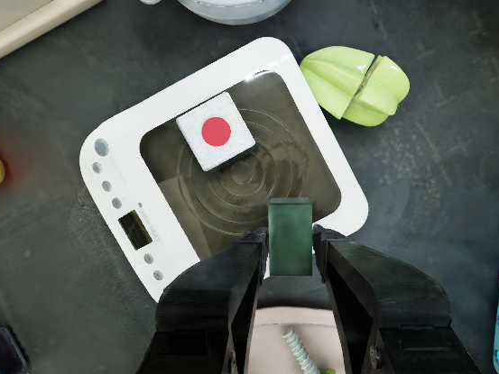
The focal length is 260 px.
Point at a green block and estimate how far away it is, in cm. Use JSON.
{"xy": [282, 256], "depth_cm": 13.1}
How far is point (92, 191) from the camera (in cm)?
20.0
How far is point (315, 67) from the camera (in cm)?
18.3
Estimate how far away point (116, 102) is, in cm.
21.7
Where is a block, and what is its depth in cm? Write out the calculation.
Position in the image: (207, 123)
Edge pixels: (201, 105), (232, 162)
Size in pixels = √((232 − 201)² + (162 − 105)²) = 65 px
Physical size ≈ 4.0 cm
Distance = focal length × physical size / size in pixels = 260 × 4.0 / 65 = 16.0 cm
